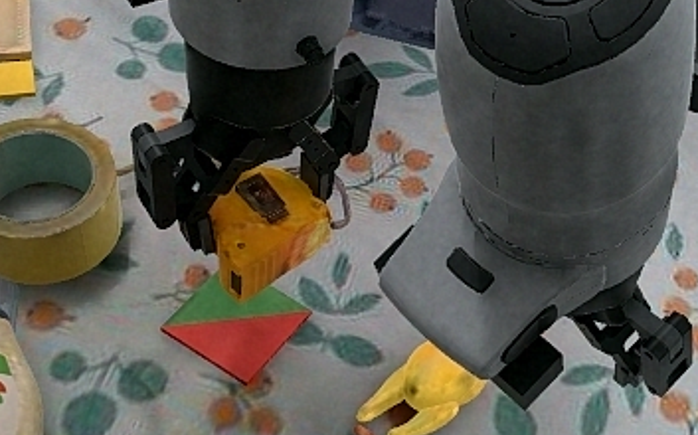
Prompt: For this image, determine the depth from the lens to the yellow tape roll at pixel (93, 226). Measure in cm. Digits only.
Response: 72.3

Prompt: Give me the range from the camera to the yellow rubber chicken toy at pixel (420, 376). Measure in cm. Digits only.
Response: 67.9

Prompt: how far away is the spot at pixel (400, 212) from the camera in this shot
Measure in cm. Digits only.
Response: 80.4

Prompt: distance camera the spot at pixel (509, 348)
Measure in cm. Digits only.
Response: 43.7

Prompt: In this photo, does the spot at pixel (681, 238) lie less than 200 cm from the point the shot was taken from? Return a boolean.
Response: True

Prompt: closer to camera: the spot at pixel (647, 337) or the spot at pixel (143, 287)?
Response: spot at pixel (647, 337)

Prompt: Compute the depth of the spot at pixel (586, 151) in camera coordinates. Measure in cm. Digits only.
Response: 34.4

